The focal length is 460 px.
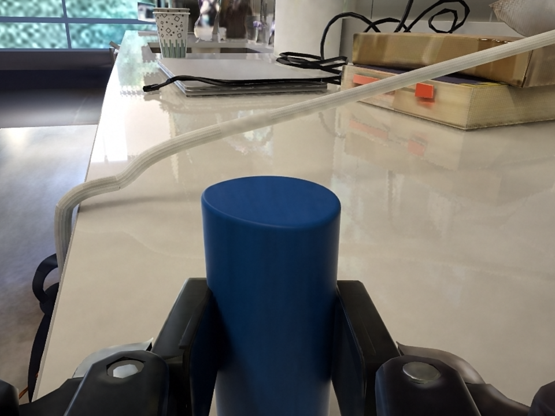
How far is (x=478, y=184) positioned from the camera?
0.34 meters

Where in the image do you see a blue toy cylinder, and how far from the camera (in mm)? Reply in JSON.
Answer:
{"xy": [279, 341], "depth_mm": 90}

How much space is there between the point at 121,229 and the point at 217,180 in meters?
0.10

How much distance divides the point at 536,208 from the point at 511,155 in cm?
13.3

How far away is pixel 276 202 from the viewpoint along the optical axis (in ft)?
0.29

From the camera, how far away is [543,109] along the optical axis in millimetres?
547

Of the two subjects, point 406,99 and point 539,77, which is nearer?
point 539,77

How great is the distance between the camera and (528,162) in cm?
39.7

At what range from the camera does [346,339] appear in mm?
88

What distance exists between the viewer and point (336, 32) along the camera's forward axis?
47.40 inches

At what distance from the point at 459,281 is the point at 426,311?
33mm

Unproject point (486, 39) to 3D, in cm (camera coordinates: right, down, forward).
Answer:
(23.1, -18.7, 51.0)

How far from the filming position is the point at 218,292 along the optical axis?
0.308 feet

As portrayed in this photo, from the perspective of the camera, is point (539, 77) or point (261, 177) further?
point (539, 77)

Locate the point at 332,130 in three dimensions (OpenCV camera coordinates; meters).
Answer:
(0.059, -0.082, 0.489)

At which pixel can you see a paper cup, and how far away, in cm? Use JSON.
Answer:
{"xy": [171, 24], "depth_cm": 111.2}

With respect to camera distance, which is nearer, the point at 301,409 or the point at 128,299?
the point at 301,409

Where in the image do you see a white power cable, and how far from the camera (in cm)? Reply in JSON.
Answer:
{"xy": [441, 67], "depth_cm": 33.5}

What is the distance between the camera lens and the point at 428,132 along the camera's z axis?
19.43 inches

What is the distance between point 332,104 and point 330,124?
207 mm
